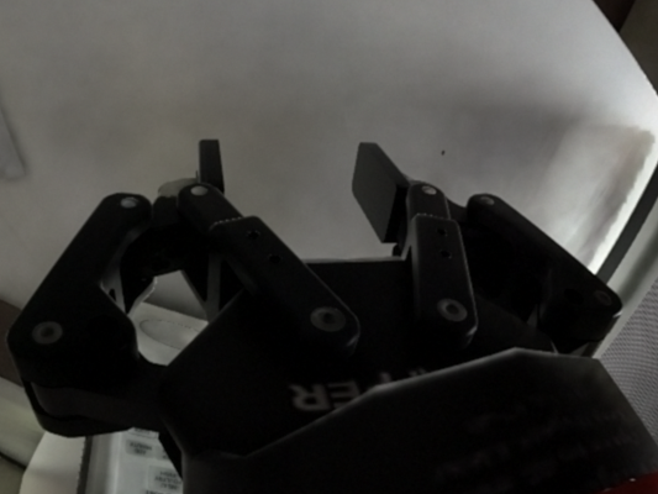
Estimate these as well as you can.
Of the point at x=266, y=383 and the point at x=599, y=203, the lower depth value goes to the point at x=266, y=383.
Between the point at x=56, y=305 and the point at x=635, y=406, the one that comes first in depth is the point at x=56, y=305.
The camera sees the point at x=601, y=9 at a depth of 114.0 cm.
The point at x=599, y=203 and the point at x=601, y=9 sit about 110.0 cm from each other.
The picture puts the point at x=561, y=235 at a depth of 46.1 cm.
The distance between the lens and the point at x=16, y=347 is 6.5 cm.
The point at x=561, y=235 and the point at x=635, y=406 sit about 20.4 cm from each other.
